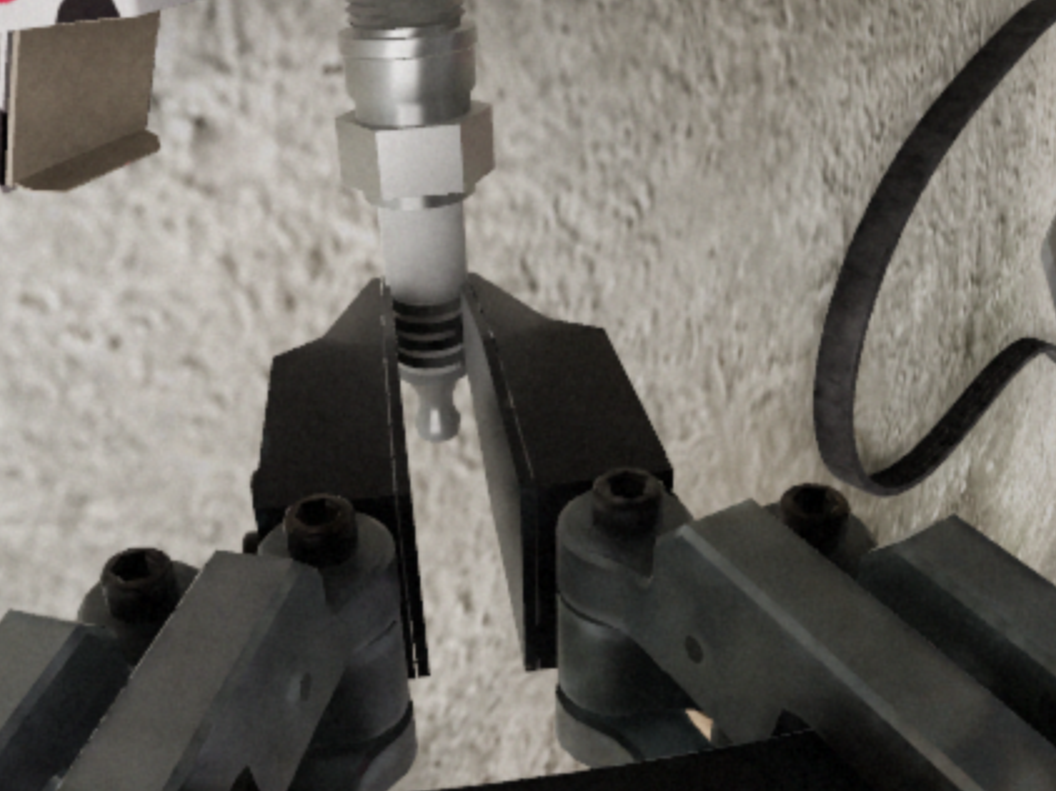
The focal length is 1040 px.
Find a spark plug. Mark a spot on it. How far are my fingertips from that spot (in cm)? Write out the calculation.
Where the fingertips would meet: pixel (422, 290), depth: about 13.8 cm
Spark plug: pixel (414, 26), depth: about 10.7 cm
Forward = object depth - fingertip depth = 10.7 - 13.8 = -3.1 cm
Right of the fingertips: about -0.1 cm
Down from the fingertips: about -2.6 cm
Total distance = sqrt(forward^2 + right^2 + down^2) = sqrt((-3.1)^2 + (-0.1)^2 + (-2.6)^2) = 4.0 cm
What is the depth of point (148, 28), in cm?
13.2
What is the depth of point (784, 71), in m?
0.289
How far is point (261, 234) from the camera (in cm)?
19.5
